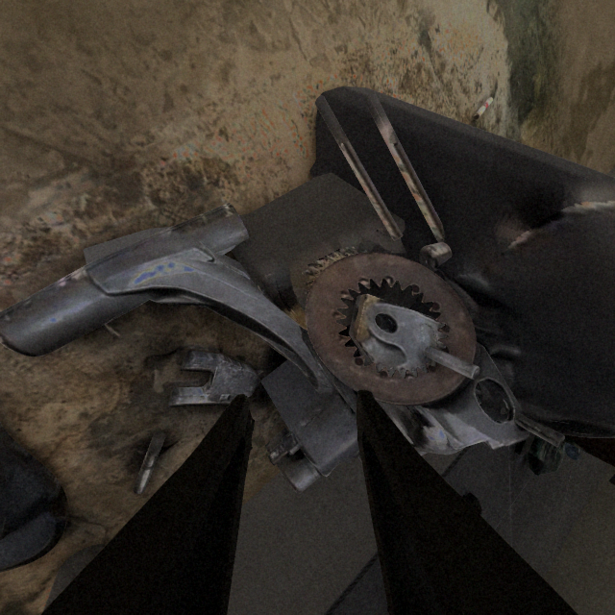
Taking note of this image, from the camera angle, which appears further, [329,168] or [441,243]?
[329,168]

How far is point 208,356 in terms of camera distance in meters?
0.290

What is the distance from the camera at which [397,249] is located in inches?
7.22

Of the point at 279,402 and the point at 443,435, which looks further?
the point at 279,402

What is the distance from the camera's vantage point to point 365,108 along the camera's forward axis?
0.731ft

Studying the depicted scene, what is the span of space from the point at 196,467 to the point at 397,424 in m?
0.179

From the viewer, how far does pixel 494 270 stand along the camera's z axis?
136 mm

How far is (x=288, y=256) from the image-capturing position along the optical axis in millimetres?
201

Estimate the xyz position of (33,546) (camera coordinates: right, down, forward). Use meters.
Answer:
(-0.283, 0.246, 0.250)

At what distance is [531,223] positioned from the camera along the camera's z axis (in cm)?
11.8

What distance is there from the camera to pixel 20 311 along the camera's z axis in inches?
6.97

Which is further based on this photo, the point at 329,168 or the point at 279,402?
the point at 279,402

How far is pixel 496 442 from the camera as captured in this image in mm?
157

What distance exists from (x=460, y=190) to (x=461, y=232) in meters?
0.024

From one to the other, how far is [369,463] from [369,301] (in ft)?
0.307

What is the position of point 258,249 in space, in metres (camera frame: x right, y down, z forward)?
(-0.044, -0.052, 0.216)

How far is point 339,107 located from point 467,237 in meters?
0.205

